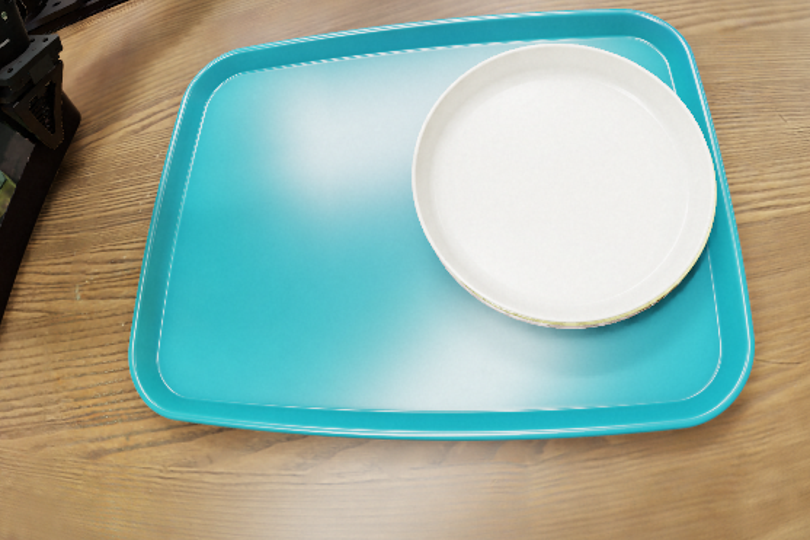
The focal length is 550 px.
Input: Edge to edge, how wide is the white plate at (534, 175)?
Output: About 18.6 cm
